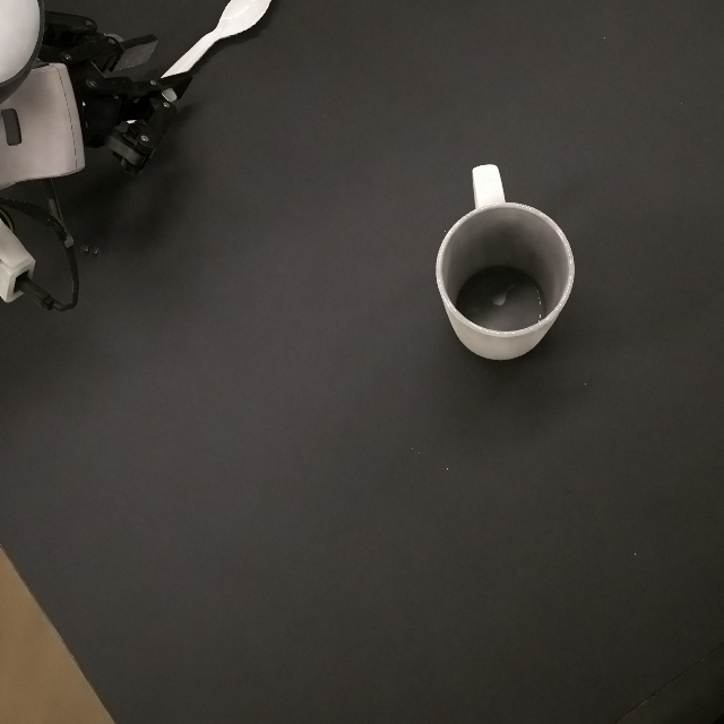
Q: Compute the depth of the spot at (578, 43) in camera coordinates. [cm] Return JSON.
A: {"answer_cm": 110.2}
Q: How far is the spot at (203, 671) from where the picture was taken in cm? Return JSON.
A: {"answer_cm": 104.2}
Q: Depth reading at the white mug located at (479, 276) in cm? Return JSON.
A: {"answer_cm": 107.1}
